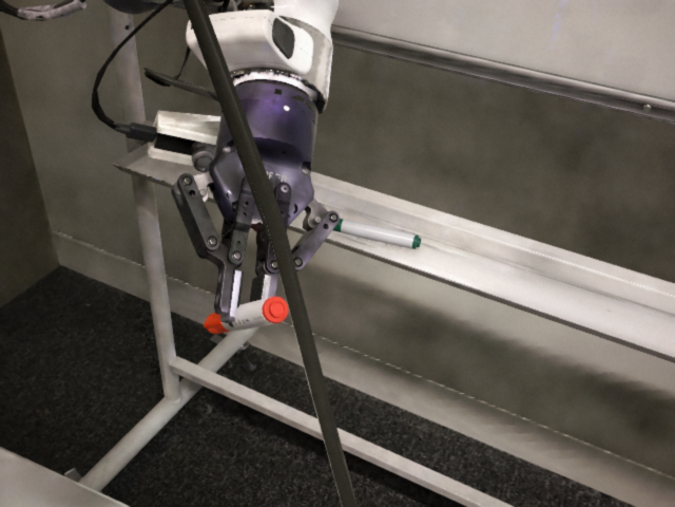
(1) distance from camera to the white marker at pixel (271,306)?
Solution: 0.45 m
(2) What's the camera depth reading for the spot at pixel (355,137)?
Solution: 1.18 m
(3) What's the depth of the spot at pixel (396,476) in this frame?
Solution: 1.35 m
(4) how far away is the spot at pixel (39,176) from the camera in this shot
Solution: 1.66 m
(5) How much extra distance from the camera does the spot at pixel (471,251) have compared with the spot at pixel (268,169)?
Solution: 0.29 m
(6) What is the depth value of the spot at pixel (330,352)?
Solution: 1.50 m
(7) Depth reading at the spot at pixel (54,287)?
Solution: 1.74 m
